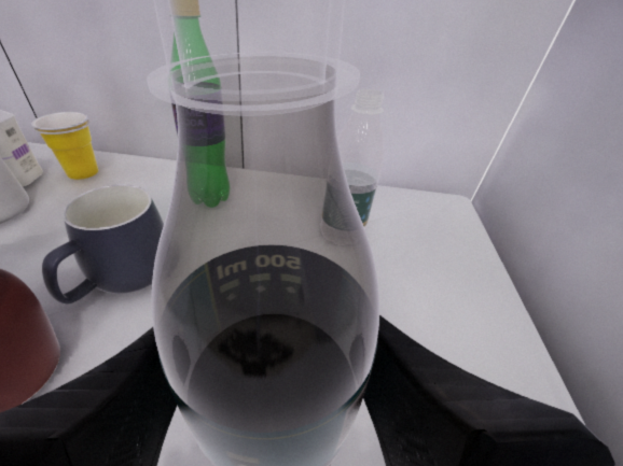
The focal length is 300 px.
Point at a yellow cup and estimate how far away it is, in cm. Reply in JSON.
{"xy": [57, 118], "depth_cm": 48.6}
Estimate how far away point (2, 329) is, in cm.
20.1
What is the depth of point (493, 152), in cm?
45.4
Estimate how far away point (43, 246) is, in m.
0.376
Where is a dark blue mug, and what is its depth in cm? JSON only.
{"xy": [126, 225], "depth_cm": 27.4}
